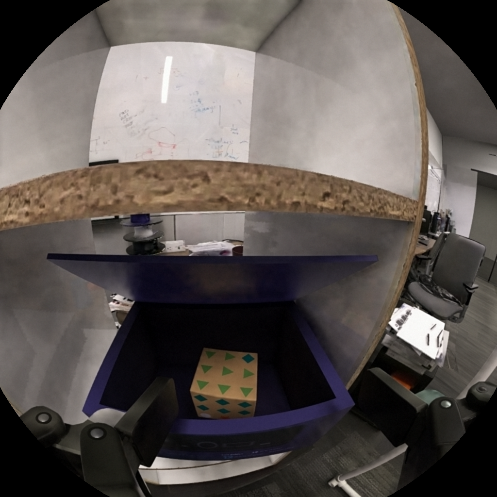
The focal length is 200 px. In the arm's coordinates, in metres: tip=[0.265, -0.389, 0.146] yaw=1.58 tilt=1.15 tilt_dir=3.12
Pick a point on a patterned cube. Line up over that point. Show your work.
Patterned cube: pixel (230, 390)
Going straight down, the gripper lands at: (251, 444)
Gap right in the image ≈ -0.022 m
Gap up in the image ≈ 0.036 m
Image right, in the arm's axes = (cos(yaw), sin(yaw)) = (cos(1.58), sin(1.58)) = (-0.009, 1.000)
Image up, in the arm's axes = (-sin(yaw), cos(yaw)) = (-1.000, -0.009)
Move = gap right × image right + gap up × image up = -0.022 × (-0.009, 1.000) + 0.036 × (-1.000, -0.009) = (-0.036, -0.022) m
Target = tip + move = (0.265, -0.389) + (-0.036, -0.022) = (0.229, -0.411) m
Length of the move = √((-0.036)² + (-0.022)²) = 0.042 m
Lined up before the move (within 0.02 m)? 0.042 ≥ 0.02, so no
